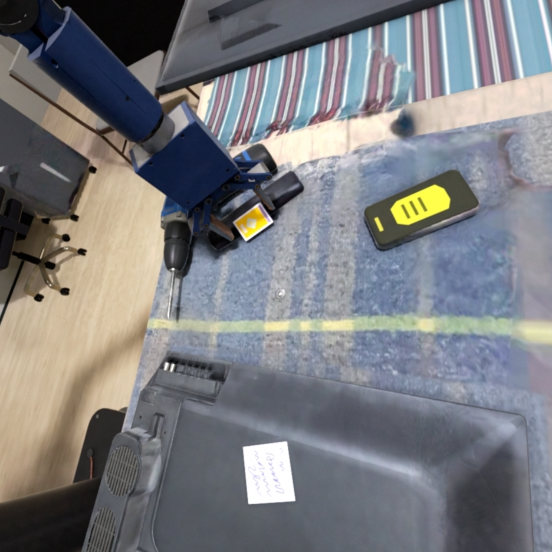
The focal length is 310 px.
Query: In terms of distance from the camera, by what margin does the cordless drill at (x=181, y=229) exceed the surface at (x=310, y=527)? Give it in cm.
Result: approx. 21.7 centimetres
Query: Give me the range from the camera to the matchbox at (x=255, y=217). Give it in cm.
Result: approx. 47.2 centimetres
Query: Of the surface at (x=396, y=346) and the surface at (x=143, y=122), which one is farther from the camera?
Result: the surface at (x=396, y=346)
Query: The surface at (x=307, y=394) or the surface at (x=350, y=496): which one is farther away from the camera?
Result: the surface at (x=307, y=394)
